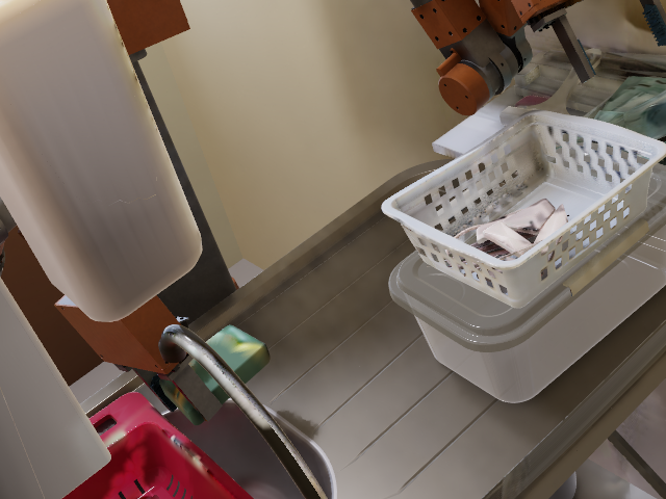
Can you tell me whether the white plastic basket at [611, 206] or the metallic tap spout at [174, 339] is closer to the camera?
metallic tap spout
How far into the scene is pixel [42, 324], counting from the camera? [feet]
9.1
From the camera's point of view, is pixel [277, 376] or pixel [544, 56] farther away?
pixel [544, 56]
Could you tell me how far apart the white plastic basket at [611, 206] and pixel [86, 373] really are? [feet]
7.4
Could you estimate how far pixel [183, 468] is from the camera? [feet]
3.7
how far past pixel [479, 150] is pixel [86, 373], depth-wise
[feet]
6.0
Is distance camera to pixel [175, 156] smaller than 9.1 ft? Write 1 for yes and 0 for no.
1
Tell me the distance between the metallic tap spout at [174, 339] and pixel [544, 56]. [feet]
3.1
